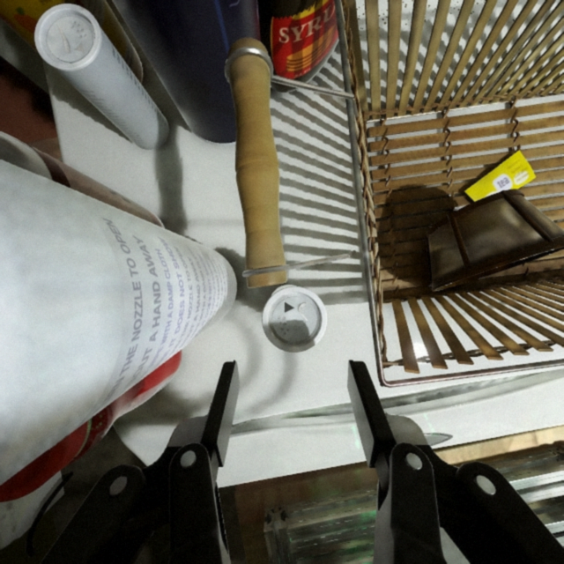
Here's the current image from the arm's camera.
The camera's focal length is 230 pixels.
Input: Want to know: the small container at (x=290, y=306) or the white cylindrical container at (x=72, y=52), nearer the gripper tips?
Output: The small container.
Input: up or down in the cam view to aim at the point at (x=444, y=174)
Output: Up.
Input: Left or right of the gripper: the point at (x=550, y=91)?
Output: Right.
